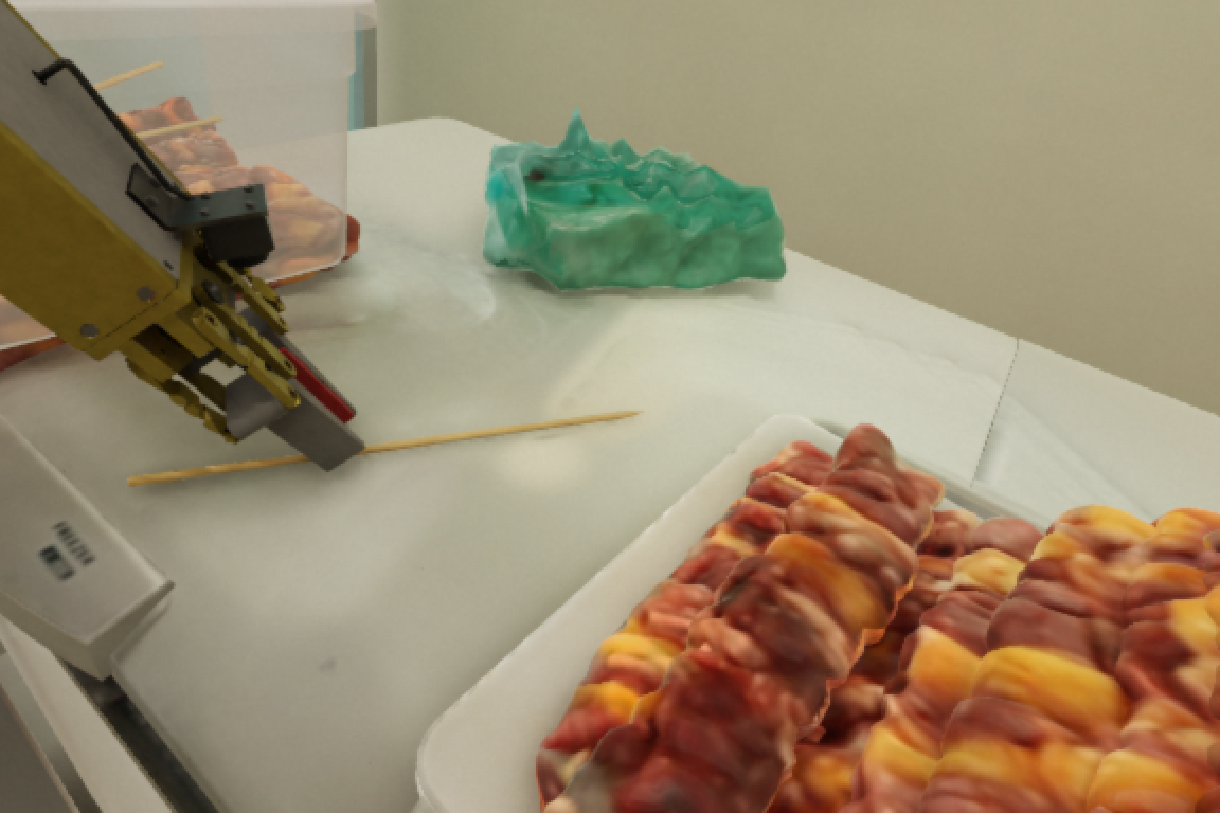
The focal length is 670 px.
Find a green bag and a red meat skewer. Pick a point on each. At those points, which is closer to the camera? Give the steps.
Green bag: at (714, 238), depth ≈ 53.8 cm
Red meat skewer: at (858, 534), depth ≈ 26.8 cm
Comparison: 26.8 < 53.8
Closer to the camera: red meat skewer
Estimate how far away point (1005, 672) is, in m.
0.196
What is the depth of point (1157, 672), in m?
0.187
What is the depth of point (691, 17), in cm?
94.3
